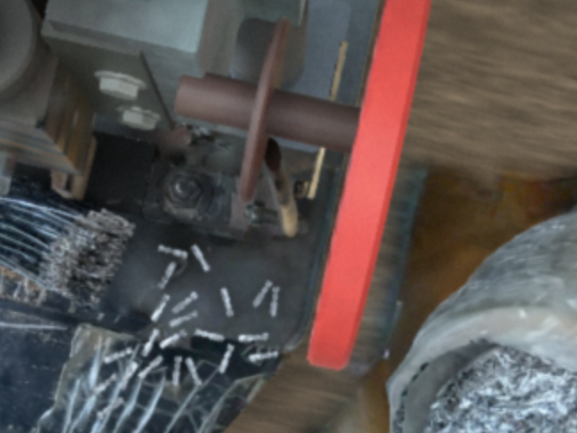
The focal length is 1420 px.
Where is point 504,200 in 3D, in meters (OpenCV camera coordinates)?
(0.137, -0.010, 0.892)

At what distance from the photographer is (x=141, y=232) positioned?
2.709 feet

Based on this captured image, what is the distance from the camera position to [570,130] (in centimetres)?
89.7

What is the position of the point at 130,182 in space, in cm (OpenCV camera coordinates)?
(-8.7, -1.9, 80.6)

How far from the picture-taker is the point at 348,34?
0.840 meters

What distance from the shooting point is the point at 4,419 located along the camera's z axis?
0.812 meters

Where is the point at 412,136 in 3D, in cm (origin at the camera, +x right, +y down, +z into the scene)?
(7.9, -5.1, 89.7)

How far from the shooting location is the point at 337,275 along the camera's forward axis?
44.3 centimetres

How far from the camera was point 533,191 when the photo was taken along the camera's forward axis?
89.2 cm

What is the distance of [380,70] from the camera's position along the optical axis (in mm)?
436

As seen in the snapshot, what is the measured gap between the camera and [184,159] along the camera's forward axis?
831mm

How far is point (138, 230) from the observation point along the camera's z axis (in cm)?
82.6
